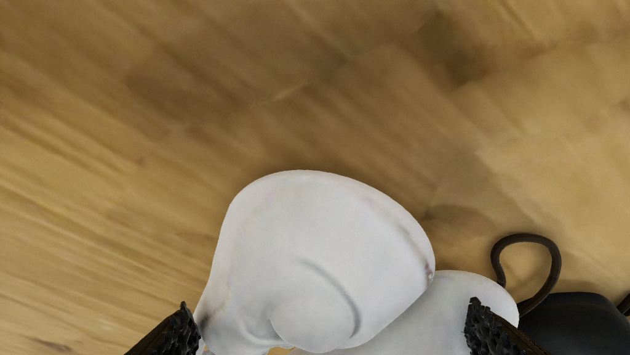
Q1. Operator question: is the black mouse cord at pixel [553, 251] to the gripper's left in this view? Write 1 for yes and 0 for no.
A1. 0

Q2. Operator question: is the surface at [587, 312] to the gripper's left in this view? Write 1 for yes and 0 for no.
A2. 0

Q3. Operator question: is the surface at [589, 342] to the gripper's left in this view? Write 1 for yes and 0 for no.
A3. 0

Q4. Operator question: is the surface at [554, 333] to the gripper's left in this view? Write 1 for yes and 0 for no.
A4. 0

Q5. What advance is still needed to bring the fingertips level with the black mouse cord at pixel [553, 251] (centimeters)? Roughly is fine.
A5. 3

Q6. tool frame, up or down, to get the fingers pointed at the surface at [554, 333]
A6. down

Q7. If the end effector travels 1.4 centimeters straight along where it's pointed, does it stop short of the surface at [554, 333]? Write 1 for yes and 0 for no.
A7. 1

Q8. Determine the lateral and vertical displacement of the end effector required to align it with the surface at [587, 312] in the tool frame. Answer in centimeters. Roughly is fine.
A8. 12 to the right, 3 down

